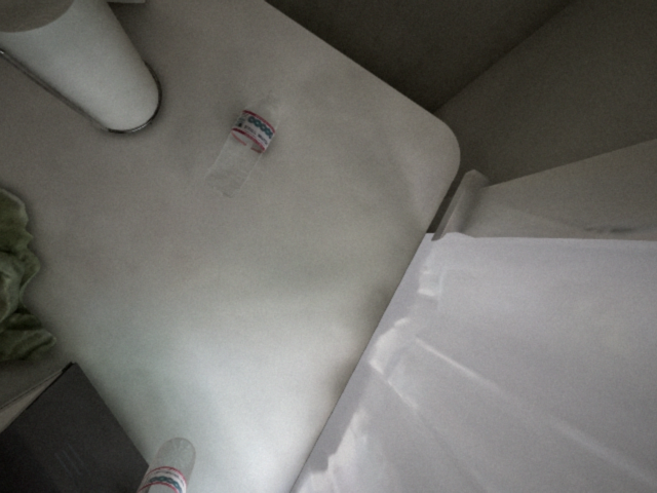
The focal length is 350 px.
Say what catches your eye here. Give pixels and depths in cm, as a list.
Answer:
- water bottle [220,175]: 56.3 cm
- paper towel holder [25,72]: 38.0 cm

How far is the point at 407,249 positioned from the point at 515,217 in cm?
20.1

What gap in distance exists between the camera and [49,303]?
1.825 ft

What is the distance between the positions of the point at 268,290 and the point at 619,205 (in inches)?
19.70

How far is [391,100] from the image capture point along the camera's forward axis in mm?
679

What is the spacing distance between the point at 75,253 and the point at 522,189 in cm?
72.2

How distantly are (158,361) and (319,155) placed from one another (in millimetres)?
456

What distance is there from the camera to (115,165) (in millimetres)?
579

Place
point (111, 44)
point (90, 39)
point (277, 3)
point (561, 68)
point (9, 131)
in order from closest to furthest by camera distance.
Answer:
point (90, 39)
point (111, 44)
point (9, 131)
point (561, 68)
point (277, 3)

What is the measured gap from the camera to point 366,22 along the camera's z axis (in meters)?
1.192

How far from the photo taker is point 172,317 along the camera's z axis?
59.3 cm

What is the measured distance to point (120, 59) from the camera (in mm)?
424

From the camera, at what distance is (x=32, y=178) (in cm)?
55.5

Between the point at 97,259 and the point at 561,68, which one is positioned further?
the point at 561,68

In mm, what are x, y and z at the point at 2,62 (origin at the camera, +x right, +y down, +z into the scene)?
(-521, -294, 549)

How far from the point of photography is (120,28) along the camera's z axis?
1.385 feet

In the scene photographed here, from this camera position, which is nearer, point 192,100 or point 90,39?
point 90,39

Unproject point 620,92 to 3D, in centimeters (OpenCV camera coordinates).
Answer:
(43.4, -22.8, 53.2)
